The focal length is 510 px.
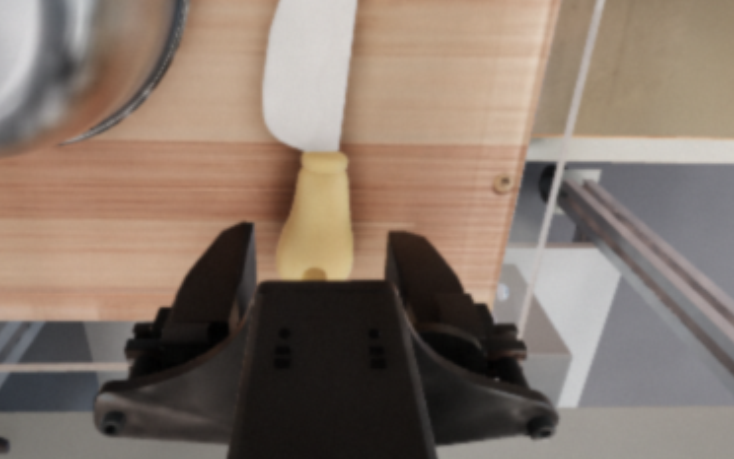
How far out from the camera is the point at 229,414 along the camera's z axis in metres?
0.110

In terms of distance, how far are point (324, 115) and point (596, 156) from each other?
17.3 centimetres

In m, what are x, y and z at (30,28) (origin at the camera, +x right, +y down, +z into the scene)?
(-0.072, -0.043, 0.100)

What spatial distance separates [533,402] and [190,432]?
0.074 m

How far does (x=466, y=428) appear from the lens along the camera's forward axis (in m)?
0.118

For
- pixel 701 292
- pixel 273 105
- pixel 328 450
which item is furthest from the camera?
pixel 701 292

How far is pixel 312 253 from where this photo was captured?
6.83 inches

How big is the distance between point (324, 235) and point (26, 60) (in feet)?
0.325

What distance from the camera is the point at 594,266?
0.635 meters

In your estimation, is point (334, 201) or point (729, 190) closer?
point (334, 201)

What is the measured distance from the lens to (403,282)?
0.457 feet

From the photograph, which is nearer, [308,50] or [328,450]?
[328,450]

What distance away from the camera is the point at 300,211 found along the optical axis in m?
0.170

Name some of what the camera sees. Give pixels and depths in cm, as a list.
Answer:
- toy knife (318, 2): 14.5 cm

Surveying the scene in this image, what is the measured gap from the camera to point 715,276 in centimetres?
90.9

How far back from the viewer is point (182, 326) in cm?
11.7

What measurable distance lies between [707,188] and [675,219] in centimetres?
6.2

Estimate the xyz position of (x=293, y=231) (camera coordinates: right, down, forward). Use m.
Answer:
(-0.026, 0.001, 0.173)
